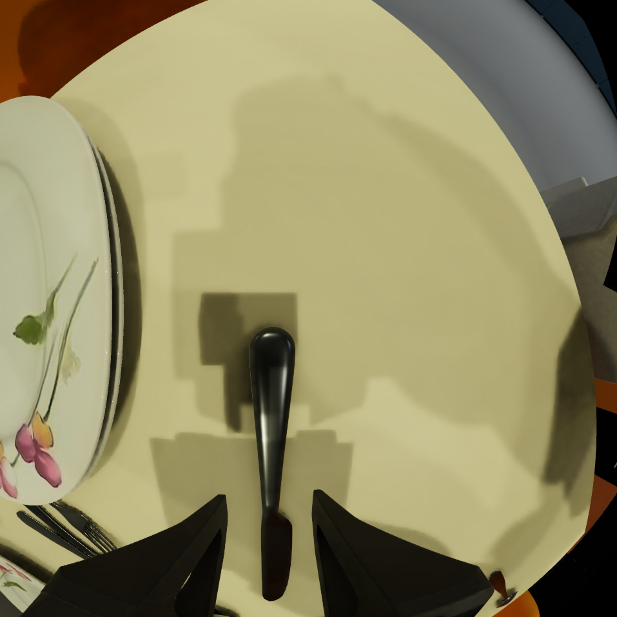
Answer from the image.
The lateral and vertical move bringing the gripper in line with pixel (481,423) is 0.131 m to the right and 0.003 m up.
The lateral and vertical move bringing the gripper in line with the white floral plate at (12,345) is 0.145 m to the left and 0.054 m up.
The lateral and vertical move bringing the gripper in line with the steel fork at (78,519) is 0.140 m to the left and 0.079 m down.
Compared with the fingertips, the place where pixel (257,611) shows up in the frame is lower.
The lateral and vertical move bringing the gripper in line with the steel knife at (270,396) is 0.000 m to the right and 0.035 m up.
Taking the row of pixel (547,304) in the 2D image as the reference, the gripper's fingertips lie below it.
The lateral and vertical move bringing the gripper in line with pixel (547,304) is 0.190 m to the right and 0.077 m up.
